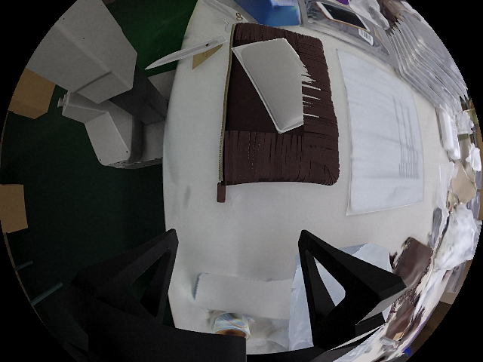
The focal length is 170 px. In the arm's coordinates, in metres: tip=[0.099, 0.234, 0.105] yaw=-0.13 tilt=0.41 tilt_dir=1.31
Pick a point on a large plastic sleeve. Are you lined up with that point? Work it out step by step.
Large plastic sleeve: at (400, 161)
Spot straight below the gripper: (234, 205)
Offset right in the image ≈ 0.373 m
Offset up in the image ≈ 0.090 m
Image right, in the arm's axes = (cos(yaw), sin(yaw)) = (cos(-0.13), sin(-0.13)) = (0.992, -0.130)
Image up, in the arm's axes = (-sin(yaw), cos(yaw)) = (0.130, 0.992)
Move = offset right · image right + offset up · image up = 0.373 · (0.992, -0.130) + 0.090 · (0.130, 0.992) = (0.382, 0.041) m
Goal = tip + move = (0.099, 0.234) + (0.382, 0.041) = (0.481, 0.275) m
Distance to move = √(0.382² + 0.041²) = 0.384 m
Lined up (within 0.02 m)? 0.384 ≥ 0.02, so no
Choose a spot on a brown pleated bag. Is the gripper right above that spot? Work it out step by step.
Brown pleated bag: at (263, 161)
Spot straight below the gripper: (234, 205)
Offset right in the image ≈ 0.036 m
Offset up in the image ≈ 0.063 m
Image right, in the arm's axes = (cos(yaw), sin(yaw)) = (cos(-0.13), sin(-0.13)) = (0.992, -0.130)
Image up, in the arm's axes = (-sin(yaw), cos(yaw)) = (0.130, 0.992)
Move = offset right · image right + offset up · image up = 0.036 · (0.992, -0.130) + 0.063 · (0.130, 0.992) = (0.044, 0.058) m
Goal = tip + move = (0.099, 0.234) + (0.044, 0.058) = (0.143, 0.292) m
Distance to move = √(0.044² + 0.058²) = 0.073 m
Lined up (within 0.02 m)? 0.073 ≥ 0.02, so no
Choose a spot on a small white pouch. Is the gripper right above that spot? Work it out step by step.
Small white pouch: at (273, 79)
Spot straight below the gripper: (234, 205)
Offset right in the image ≈ 0.050 m
Offset up in the image ≈ 0.183 m
Image right, in the arm's axes = (cos(yaw), sin(yaw)) = (cos(-0.13), sin(-0.13)) = (0.992, -0.130)
Image up, in the arm's axes = (-sin(yaw), cos(yaw)) = (0.130, 0.992)
Move = offset right · image right + offset up · image up = 0.050 · (0.992, -0.130) + 0.183 · (0.130, 0.992) = (0.073, 0.175) m
Goal = tip + move = (0.099, 0.234) + (0.073, 0.175) = (0.172, 0.409) m
Distance to move = √(0.073² + 0.175²) = 0.190 m
Lined up (within 0.02 m)? 0.190 ≥ 0.02, so no
